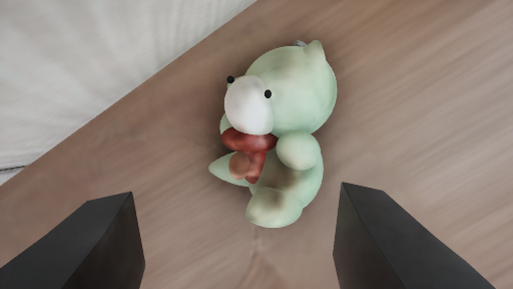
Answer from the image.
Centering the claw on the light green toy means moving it 0.4 cm to the right and 1.9 cm up.
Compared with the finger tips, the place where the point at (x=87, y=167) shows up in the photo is higher.
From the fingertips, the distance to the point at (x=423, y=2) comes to 12.6 cm.
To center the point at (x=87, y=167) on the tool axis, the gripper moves 7.5 cm to the left and 2.3 cm down.
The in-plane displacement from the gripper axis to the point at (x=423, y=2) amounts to 7.5 cm to the right and 4.7 cm up.
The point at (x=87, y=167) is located 10.4 cm from the end effector's fingertips.
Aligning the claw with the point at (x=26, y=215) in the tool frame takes 10.6 cm to the left and 4.5 cm down.
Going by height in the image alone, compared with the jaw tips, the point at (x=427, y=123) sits higher.
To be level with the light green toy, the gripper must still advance 4.6 cm.
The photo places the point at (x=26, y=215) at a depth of 16.0 cm.
